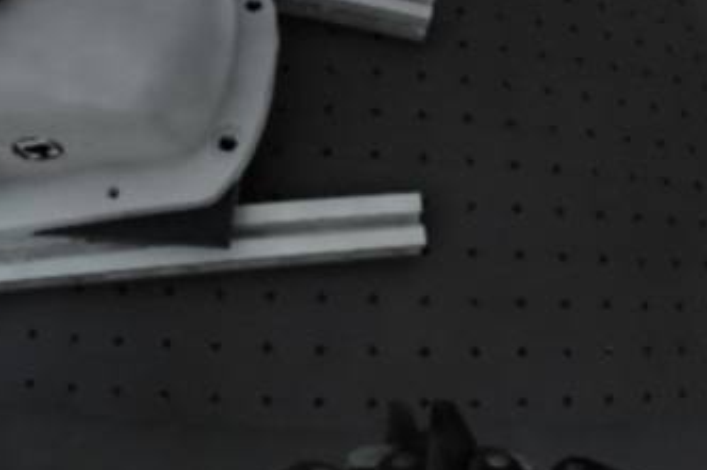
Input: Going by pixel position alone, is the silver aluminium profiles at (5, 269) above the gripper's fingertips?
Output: Yes.
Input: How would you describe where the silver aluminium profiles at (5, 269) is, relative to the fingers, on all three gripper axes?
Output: 18.7 centimetres left / 3.7 centimetres up / 8.8 centimetres forward.
